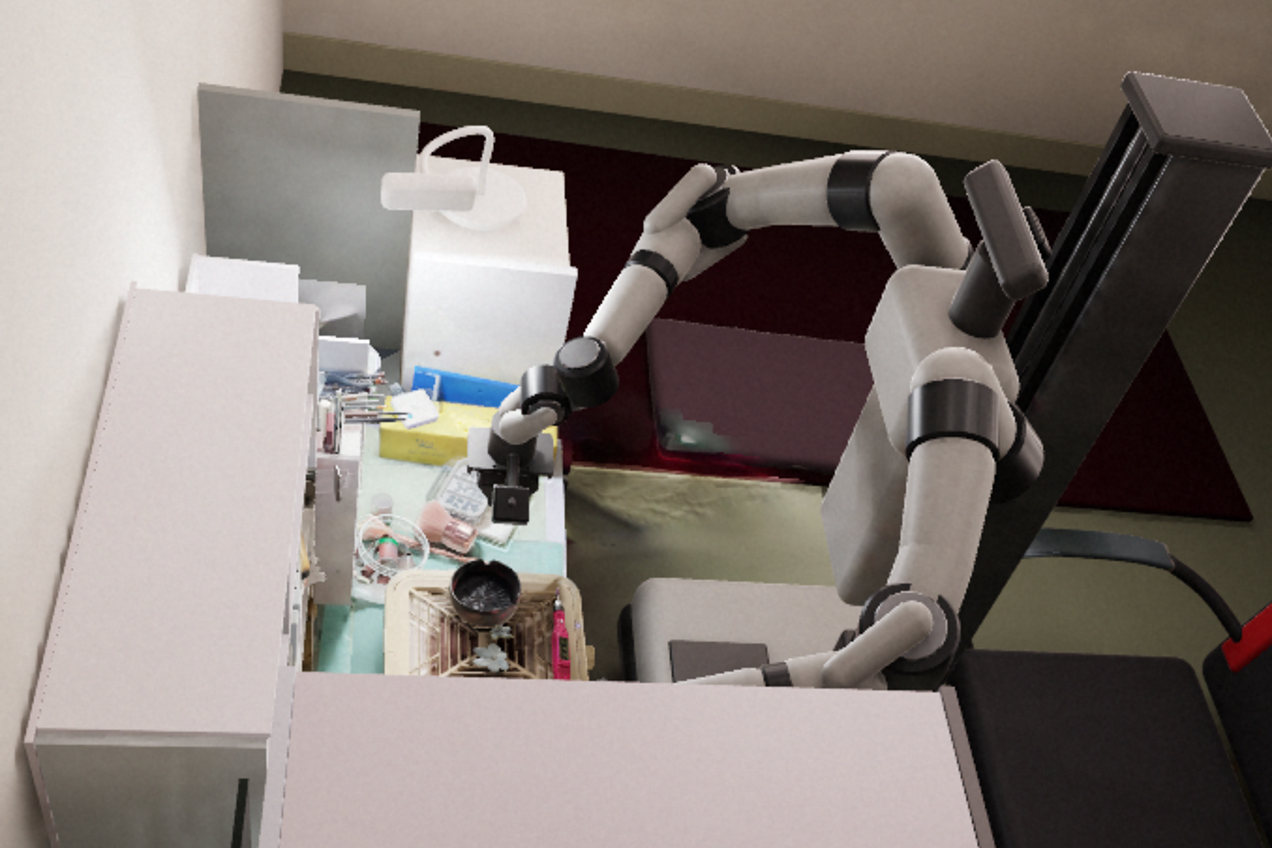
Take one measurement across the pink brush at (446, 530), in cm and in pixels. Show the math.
Actual size ≈ 7.9 cm
Edge pixels: (420, 511), (470, 547)
Size in pixels = √((470 - 420)² + (547 - 511)²) = 62 px
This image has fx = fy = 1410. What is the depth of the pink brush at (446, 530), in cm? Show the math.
Distance from the camera = focal length × actual size / size in pixels = 1410 × 7.9 / 62 = 179.7 cm
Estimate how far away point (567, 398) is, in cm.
160.1
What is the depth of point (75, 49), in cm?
106.1
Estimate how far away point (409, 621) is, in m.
1.675
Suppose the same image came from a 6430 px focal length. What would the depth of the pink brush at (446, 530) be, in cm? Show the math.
Distance from the camera = focal length × actual size / size in pixels = 6430 × 7.9 / 62 = 819.3 cm
